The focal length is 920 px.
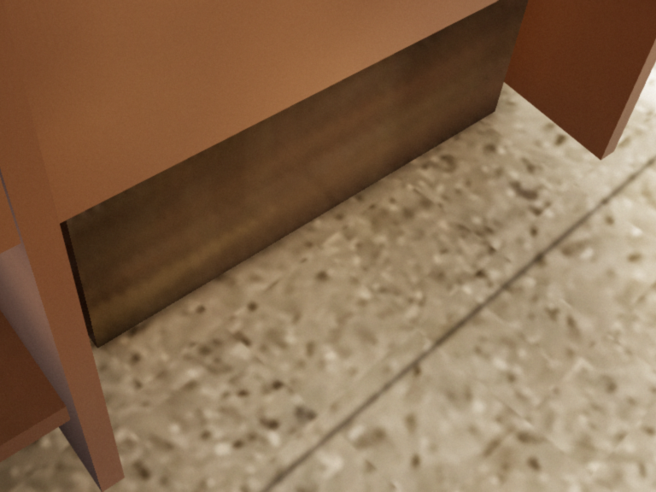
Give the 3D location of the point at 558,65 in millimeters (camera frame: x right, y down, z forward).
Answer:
(204, -160, 821)

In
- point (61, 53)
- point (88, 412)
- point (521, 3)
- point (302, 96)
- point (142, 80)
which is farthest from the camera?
point (521, 3)

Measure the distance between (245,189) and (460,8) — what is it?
22.9 centimetres

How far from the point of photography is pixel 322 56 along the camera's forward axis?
46.3 centimetres

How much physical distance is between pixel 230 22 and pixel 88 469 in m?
0.359

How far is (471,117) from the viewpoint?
33.08 inches

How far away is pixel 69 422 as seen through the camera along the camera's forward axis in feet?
1.919

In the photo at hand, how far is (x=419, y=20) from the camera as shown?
0.498 meters

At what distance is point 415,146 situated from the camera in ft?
2.650

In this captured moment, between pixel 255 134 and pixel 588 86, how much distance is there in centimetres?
32.8

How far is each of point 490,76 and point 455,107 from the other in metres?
0.042

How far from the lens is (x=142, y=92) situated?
1.295 ft

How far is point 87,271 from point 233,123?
0.218 meters

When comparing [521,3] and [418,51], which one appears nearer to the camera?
[418,51]

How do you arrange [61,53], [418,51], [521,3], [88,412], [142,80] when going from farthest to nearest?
[521,3], [418,51], [88,412], [142,80], [61,53]

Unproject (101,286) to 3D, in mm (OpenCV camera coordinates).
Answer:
(-159, 29, 641)

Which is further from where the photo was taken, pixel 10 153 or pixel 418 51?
pixel 418 51

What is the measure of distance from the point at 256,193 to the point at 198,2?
0.317 m

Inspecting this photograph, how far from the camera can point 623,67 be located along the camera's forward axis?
0.764 meters

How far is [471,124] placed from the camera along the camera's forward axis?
2.791 feet

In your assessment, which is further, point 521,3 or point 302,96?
point 521,3

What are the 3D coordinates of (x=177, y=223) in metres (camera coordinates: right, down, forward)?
(-0.107, -0.016, 0.650)

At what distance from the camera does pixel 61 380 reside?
52.1 centimetres
